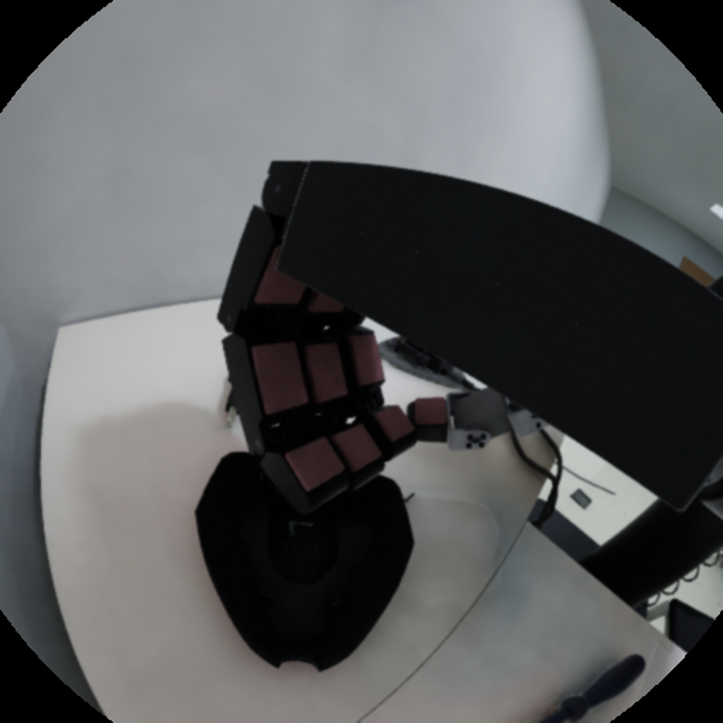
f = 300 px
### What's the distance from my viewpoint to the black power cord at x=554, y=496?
Estimated at 28.8 cm.

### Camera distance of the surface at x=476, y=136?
Roughly 62.8 cm from the viewpoint.

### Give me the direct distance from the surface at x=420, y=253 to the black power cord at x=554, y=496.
Just about 36.7 cm.

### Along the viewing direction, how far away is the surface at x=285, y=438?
Roughly 13.1 cm.

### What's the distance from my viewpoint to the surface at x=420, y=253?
I'd estimate 6.1 cm.

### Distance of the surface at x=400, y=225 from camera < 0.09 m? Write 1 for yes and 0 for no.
1

